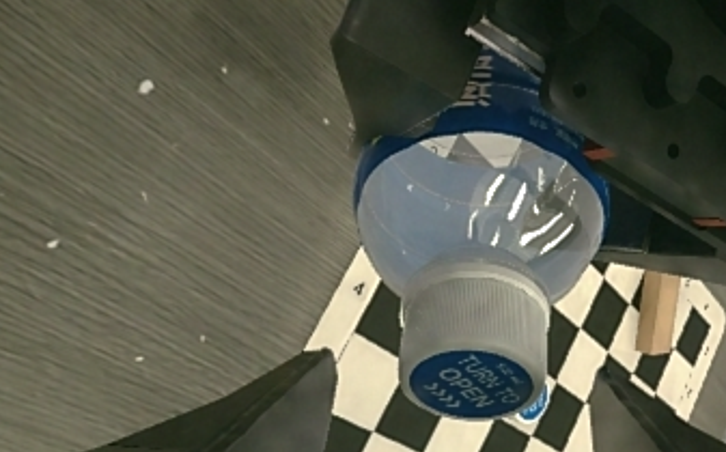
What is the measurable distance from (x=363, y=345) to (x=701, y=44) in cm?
23.5

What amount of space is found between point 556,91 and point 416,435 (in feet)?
0.877

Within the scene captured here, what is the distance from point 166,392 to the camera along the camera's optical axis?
10.62 inches

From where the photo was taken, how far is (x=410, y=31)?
0.372ft

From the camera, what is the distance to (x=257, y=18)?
0.281m

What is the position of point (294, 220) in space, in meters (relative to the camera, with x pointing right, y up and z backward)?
(-0.026, 0.001, -0.293)

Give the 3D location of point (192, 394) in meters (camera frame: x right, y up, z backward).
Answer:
(-0.064, -0.068, -0.275)

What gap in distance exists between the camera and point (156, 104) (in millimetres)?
263

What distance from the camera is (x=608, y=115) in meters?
0.101

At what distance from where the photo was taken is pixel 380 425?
12.66 inches

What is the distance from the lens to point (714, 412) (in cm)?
50.8

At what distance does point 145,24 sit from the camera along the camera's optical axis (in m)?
0.260
